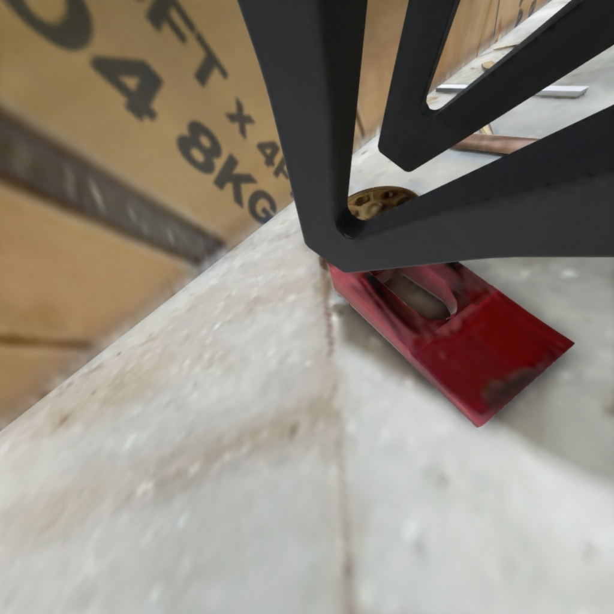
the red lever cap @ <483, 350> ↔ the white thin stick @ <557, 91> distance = 0.204 metres
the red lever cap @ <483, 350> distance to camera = 0.063 metres
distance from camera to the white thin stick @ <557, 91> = 0.139 metres
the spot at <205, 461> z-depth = 0.070 metres
